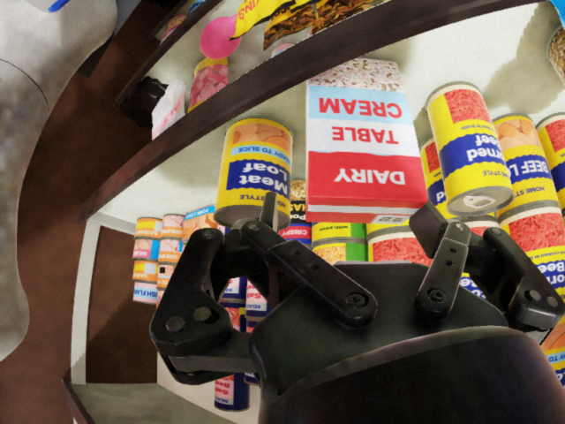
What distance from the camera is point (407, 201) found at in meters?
0.134

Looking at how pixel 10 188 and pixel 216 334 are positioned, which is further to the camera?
pixel 10 188

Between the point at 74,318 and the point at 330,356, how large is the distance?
57.6 centimetres

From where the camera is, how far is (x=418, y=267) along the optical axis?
93mm

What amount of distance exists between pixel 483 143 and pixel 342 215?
112 mm

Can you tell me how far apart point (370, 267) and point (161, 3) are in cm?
103.6

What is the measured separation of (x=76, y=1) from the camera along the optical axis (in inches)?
6.33

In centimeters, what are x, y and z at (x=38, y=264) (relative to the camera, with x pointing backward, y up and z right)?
(-39.6, -10.1, -46.8)

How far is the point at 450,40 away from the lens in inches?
5.53

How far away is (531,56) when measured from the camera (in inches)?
5.02

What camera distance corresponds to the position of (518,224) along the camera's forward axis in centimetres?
17.4

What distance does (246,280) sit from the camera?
14.87 inches

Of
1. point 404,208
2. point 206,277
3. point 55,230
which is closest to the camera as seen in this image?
point 206,277

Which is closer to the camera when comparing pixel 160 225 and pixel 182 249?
pixel 182 249

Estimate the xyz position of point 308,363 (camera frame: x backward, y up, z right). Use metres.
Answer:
(-0.062, -0.037, 0.006)

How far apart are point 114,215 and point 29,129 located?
394 mm

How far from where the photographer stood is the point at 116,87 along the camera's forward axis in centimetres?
59.1
